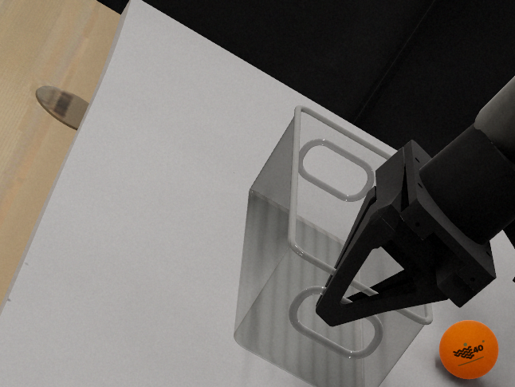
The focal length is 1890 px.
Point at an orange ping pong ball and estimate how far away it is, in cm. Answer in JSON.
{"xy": [465, 351], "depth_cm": 127.8}
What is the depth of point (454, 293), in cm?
104.7
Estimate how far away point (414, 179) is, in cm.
105.2
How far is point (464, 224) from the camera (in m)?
1.051
